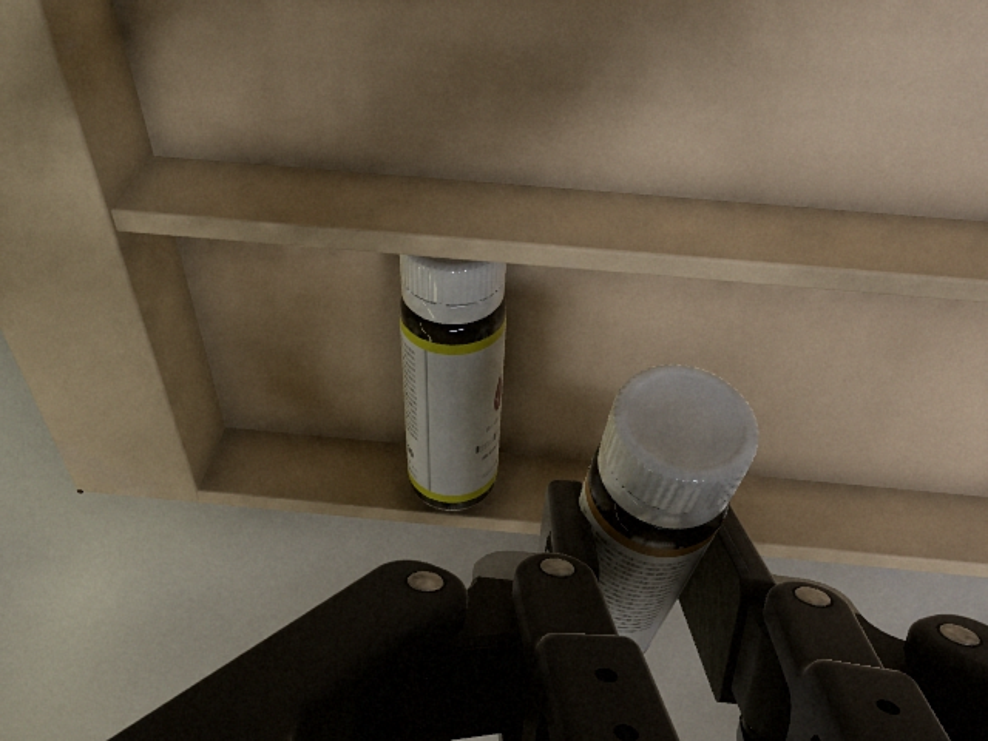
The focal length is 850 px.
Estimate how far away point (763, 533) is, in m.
0.223
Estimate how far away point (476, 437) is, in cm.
20.4
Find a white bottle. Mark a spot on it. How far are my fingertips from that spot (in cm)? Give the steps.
Where the fingertips would meet: pixel (628, 530), depth ~ 16.7 cm
White bottle: pixel (442, 355), depth ~ 18.4 cm
Ahead = object depth - fingertip depth = 18.4 - 16.7 = 1.7 cm
Right of the fingertips ~ -3.8 cm
Down from the fingertips ~ -3.5 cm
Distance = sqrt(ahead**2 + right**2 + down**2) = sqrt(1.7**2 + (-3.8)**2 + (-3.5)**2) = 5.4 cm
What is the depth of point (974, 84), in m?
0.158
